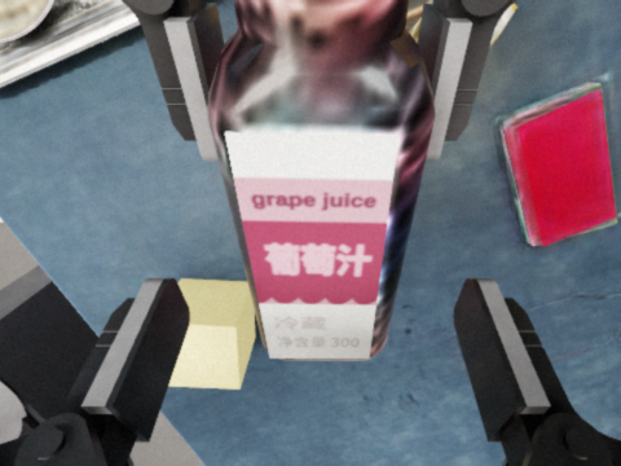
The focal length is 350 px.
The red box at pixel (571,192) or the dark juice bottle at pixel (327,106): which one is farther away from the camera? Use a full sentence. Out of the red box at pixel (571,192) and the dark juice bottle at pixel (327,106), the one further from the camera is the red box.
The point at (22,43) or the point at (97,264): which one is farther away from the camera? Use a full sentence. Out of the point at (22,43) and the point at (97,264), the one further from the camera is the point at (97,264).
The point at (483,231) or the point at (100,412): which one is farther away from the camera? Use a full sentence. Out of the point at (483,231) and the point at (100,412), the one further from the camera is the point at (483,231).
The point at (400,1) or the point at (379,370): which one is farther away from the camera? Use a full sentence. Out of the point at (400,1) and the point at (379,370), the one further from the camera is the point at (379,370).
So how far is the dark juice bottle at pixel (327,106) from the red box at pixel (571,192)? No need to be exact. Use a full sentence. Going straight from the dark juice bottle at pixel (327,106) to the red box at pixel (571,192) covers 12 inches.
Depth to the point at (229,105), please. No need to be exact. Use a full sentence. The depth at the point at (229,105) is 3 inches.
